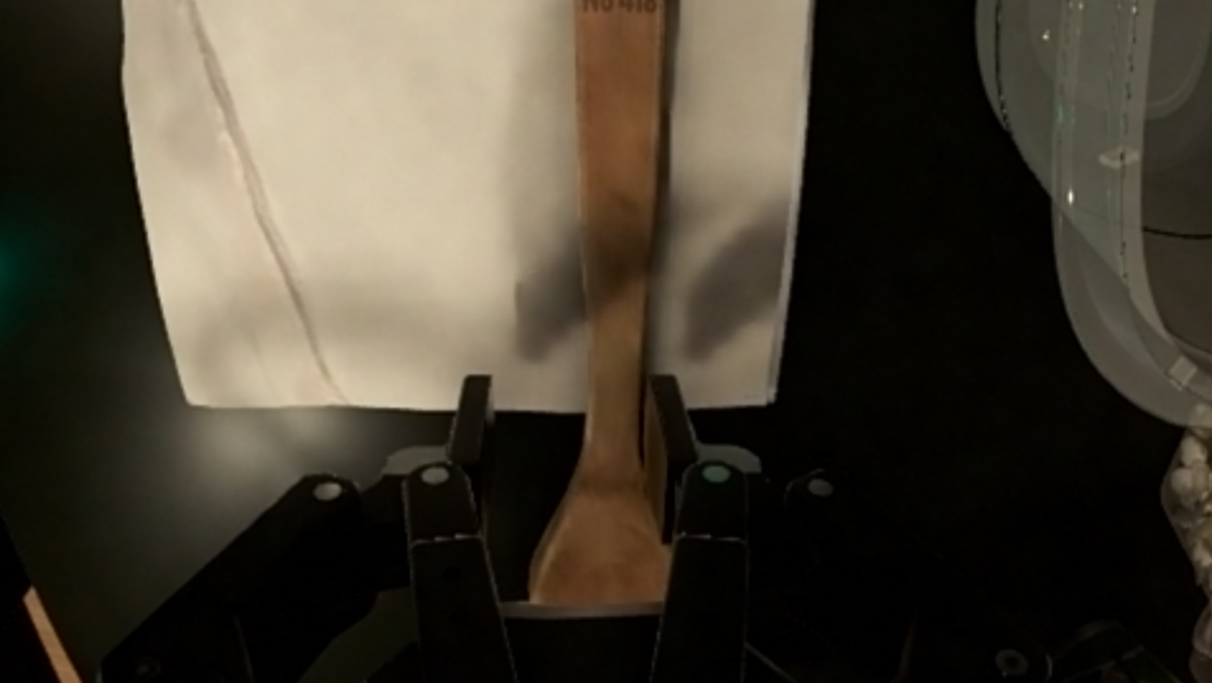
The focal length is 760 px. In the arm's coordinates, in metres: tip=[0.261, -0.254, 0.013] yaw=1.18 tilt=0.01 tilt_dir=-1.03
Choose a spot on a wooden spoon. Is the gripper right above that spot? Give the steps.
Wooden spoon: at (609, 567)
Spot straight below the gripper: (569, 368)
Error right in the picture ≈ 0.012 m
Error up in the picture ≈ -0.063 m
Picture right, in the arm's axes = (cos(yaw), sin(yaw)) = (cos(1.18), sin(1.18)) = (0.381, 0.925)
Picture up, in the arm's axes = (-sin(yaw), cos(yaw)) = (-0.925, 0.381)
Move = error right * picture right + error up * picture up = 0.012 * (0.381, 0.925) + (-0.063) * (-0.925, 0.381) = (0.063, -0.013) m
Target = tip + move = (0.261, -0.254) + (0.063, -0.013) = (0.324, -0.267) m
Distance to move = sqrt(0.063^2 + (-0.013)^2) = 0.064 m
Lined up (within 0.02 m)? 0.064 >= 0.02, so no
